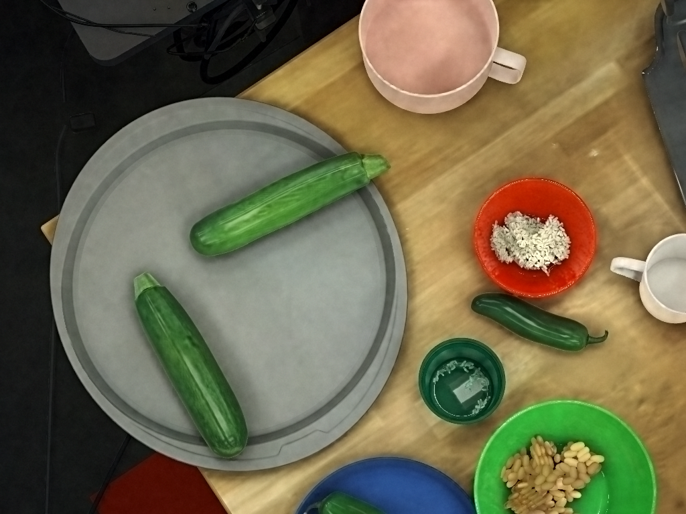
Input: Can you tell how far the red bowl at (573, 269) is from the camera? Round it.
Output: 1.6 meters
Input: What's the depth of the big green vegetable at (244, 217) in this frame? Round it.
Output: 1.6 meters
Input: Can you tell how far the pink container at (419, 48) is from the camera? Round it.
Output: 1.7 meters
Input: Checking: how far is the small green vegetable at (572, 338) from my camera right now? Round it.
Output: 1.6 meters
